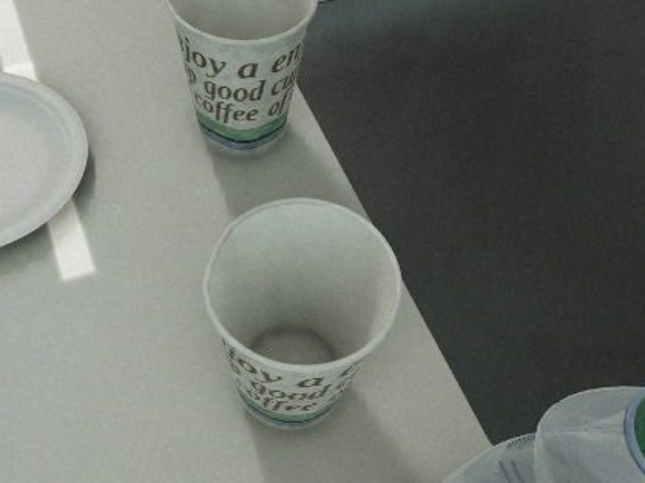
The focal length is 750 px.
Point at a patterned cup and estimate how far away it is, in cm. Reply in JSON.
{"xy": [337, 289], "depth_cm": 39.2}
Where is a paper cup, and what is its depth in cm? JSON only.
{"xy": [226, 23], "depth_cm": 49.0}
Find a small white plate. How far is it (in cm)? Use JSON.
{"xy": [16, 130], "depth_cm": 50.1}
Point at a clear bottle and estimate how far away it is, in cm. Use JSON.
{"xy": [636, 480], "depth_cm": 20.7}
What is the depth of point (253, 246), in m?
0.363
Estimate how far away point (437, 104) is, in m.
0.607
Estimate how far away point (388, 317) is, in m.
0.326
